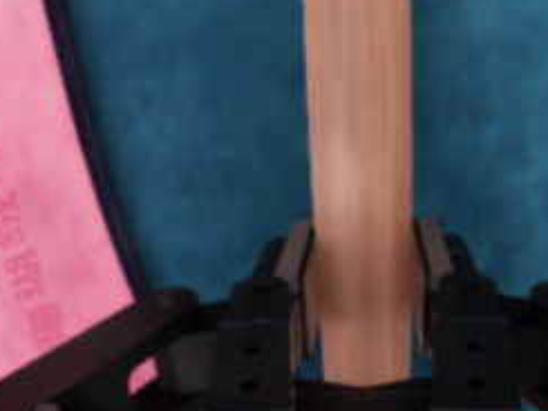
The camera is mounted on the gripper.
What distance separates the point at x=274, y=369 from the camera? -> 8.1 centimeters
Is the point at x=358, y=146 or is the point at x=70, y=271 the farther one from the camera? -> the point at x=70, y=271
Between the point at x=399, y=360 and the point at x=137, y=12, what's closest to the camera? -> the point at x=399, y=360
What's the distance from my viewpoint to the point at x=12, y=327? -> 25.4 centimeters
please estimate depth for the point at x=106, y=18 -> 20.3 centimeters
Can you measure the point at x=358, y=146 to the point at x=12, y=327? -> 20.7 centimeters
Find the distance between the point at x=274, y=369 and the point at x=399, y=360. -> 7.6 centimeters
